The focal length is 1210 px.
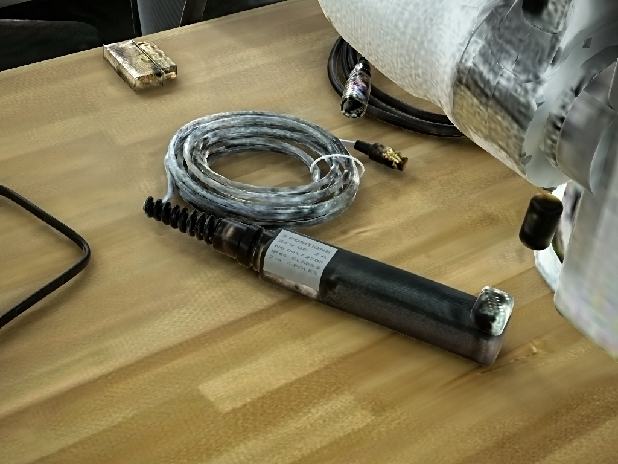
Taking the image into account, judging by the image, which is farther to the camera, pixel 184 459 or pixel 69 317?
pixel 69 317

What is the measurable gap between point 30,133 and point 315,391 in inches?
13.55

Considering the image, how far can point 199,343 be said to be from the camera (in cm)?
77.8

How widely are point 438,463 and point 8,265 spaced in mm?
320

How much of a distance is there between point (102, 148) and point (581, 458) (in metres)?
0.438

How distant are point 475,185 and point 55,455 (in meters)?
0.422

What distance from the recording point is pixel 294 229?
88.8cm

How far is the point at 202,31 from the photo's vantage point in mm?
1116

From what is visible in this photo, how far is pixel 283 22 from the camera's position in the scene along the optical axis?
3.768 feet

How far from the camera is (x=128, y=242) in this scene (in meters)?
0.853

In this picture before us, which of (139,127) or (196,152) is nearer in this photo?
(196,152)

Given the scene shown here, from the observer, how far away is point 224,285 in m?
0.827

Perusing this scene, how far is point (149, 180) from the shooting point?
91.7cm

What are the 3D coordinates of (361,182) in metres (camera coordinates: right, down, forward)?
(0.041, -0.039, 0.947)

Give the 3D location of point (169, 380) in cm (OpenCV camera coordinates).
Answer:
(-8.7, 9.2, 74.8)

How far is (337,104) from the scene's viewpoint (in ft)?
3.404

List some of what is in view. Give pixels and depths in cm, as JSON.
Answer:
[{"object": "coiled black cable", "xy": [358, 84], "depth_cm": 101.2}, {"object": "grey coiled cable", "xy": [299, 205], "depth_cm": 88.8}]
